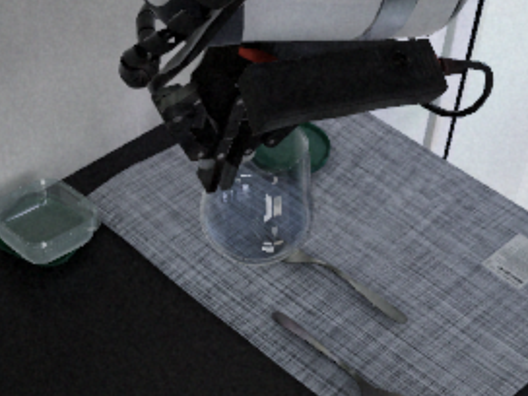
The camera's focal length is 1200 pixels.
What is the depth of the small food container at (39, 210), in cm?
116.1
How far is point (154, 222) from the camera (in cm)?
117.5
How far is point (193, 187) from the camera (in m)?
1.21
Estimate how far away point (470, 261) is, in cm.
115.4
